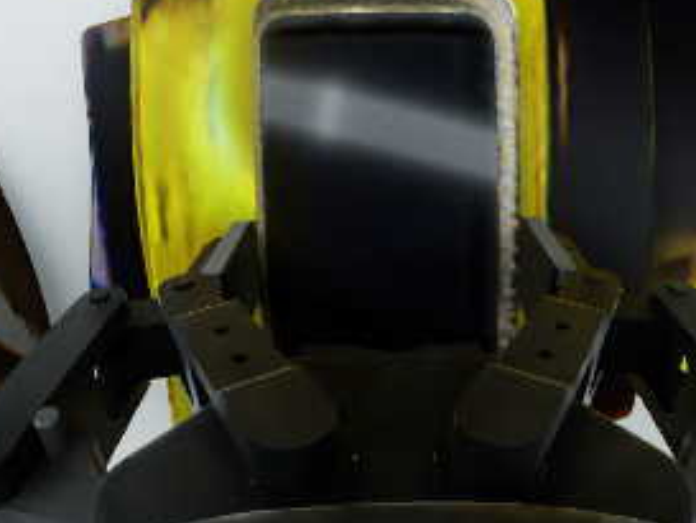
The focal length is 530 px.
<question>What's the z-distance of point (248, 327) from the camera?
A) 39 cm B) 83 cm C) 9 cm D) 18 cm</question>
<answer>C) 9 cm</answer>
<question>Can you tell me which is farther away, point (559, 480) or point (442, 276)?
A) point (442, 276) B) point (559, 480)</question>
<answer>A) point (442, 276)</answer>
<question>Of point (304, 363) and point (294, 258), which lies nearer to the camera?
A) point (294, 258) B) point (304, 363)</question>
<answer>B) point (304, 363)</answer>
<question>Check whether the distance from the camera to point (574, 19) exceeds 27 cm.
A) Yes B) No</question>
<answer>B) No</answer>
